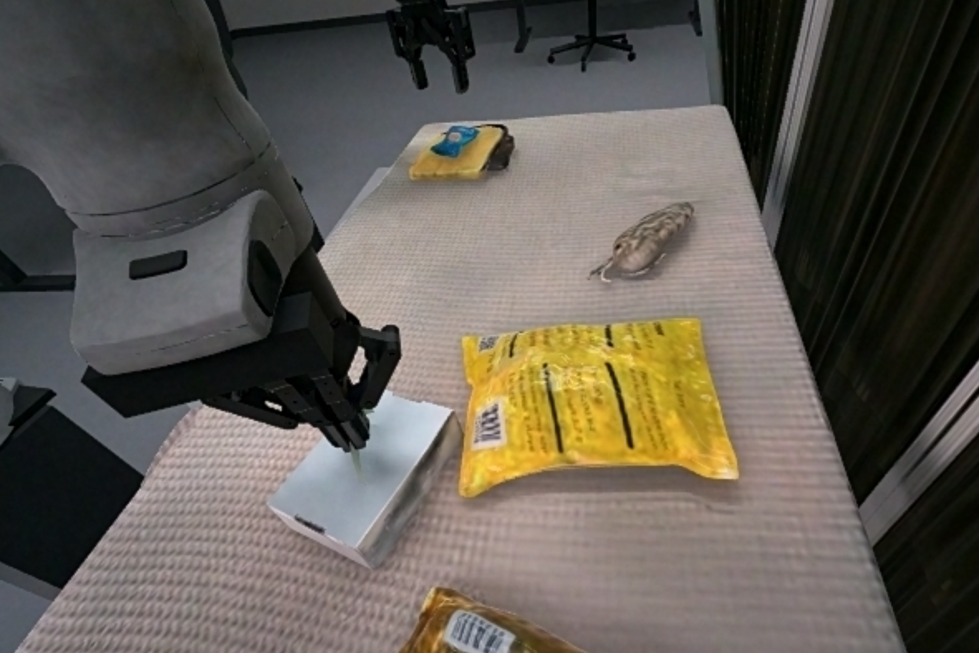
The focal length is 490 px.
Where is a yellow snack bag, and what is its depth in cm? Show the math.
Location: (573, 425)
Edges: (467, 414), (717, 397)
Span in pixels = √((717 - 467)² + (414 - 397)²) = 251 px
Physical span ≈ 21.5 cm
Depth = focal length · physical span / span in pixels = 490 · 21.5 / 251 = 42.0 cm
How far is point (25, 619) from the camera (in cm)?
109.6
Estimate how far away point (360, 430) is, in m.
0.36
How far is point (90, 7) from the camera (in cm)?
15.0
